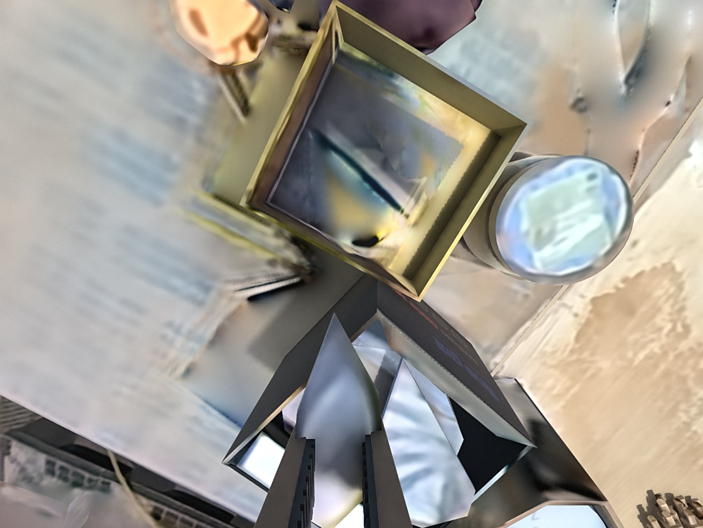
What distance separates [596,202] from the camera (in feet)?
0.561

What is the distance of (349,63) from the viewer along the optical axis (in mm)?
207

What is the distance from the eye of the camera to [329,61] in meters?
0.199

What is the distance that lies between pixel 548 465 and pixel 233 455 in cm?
19.5

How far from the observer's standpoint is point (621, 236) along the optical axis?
0.569 ft

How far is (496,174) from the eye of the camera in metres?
0.179

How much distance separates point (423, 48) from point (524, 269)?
165mm

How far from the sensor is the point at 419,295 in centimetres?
19.9

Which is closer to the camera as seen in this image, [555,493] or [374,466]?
[374,466]

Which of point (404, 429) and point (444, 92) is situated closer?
point (404, 429)

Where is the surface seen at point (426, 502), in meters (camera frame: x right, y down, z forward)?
(0.042, 0.135, 0.166)

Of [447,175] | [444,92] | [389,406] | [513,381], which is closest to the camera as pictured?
[389,406]

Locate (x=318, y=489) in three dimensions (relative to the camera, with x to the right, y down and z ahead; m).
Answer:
(-0.011, 0.074, 0.096)

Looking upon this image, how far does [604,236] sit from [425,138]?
0.128 meters

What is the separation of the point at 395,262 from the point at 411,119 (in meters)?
0.106

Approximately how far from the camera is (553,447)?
196 millimetres

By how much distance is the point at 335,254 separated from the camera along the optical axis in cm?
19.4
